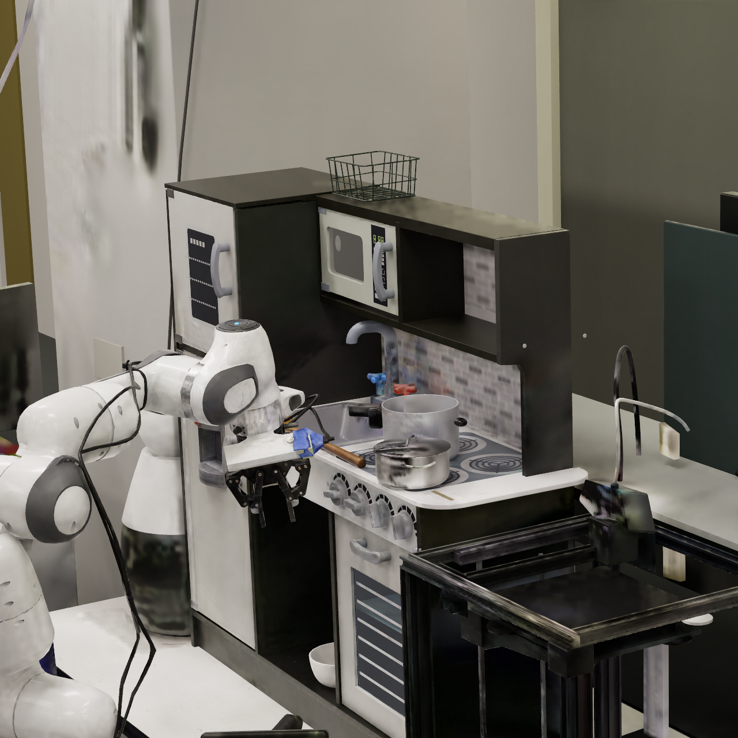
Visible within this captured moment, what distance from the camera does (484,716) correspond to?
326.5cm

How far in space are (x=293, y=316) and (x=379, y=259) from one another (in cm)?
30.1

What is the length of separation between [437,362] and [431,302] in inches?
6.77

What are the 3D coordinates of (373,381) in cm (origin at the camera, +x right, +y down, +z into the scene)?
(0.9, 2.3, 381.0)

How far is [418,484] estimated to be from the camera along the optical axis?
3.35m

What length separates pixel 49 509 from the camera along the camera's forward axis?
2986 mm

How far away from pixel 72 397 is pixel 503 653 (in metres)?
0.83

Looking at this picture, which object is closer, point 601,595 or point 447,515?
point 601,595

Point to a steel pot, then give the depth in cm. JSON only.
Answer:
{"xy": [420, 477], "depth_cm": 334.5}

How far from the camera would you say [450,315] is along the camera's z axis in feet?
11.95

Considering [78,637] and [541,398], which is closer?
[541,398]

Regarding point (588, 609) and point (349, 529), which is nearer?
point (588, 609)

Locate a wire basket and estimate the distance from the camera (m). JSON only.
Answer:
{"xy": [391, 191], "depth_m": 3.706}

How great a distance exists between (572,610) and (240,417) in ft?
2.11

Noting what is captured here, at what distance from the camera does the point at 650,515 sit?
317.9cm

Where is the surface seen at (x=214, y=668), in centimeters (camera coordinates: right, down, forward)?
(-28.8, 55.8, 408.8)

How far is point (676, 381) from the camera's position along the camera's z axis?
3.63 meters

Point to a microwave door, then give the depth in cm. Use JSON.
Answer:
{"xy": [366, 263], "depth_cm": 368.6}

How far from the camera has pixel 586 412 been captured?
155.57 inches

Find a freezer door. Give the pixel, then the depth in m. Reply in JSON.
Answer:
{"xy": [200, 254], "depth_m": 3.901}

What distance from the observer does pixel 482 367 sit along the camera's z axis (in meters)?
3.63
